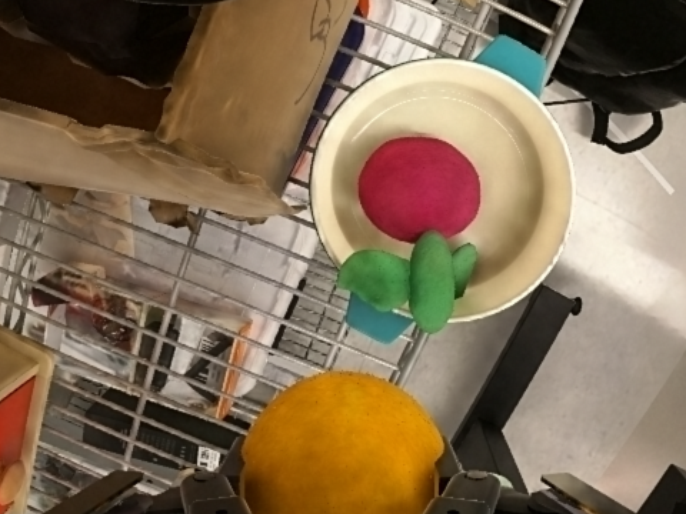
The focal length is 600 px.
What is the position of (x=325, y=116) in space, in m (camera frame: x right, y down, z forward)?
(-0.010, -0.079, 0.330)

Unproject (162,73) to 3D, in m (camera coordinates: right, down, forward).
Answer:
(-0.056, -0.060, 0.179)

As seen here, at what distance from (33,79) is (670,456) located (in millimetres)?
1321

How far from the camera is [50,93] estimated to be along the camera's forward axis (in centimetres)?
32.8

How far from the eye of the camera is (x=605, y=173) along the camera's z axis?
1.03 meters

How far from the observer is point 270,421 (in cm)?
15.1

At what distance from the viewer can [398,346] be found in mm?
1113

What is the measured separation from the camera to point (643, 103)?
0.89 metres

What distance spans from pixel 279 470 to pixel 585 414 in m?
1.13

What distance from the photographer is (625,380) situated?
3.602 ft

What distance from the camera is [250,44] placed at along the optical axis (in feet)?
0.52

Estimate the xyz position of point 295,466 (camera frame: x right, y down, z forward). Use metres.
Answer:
(-0.012, 0.051, 0.139)

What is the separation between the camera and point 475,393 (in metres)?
1.12

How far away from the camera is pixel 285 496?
0.450 feet
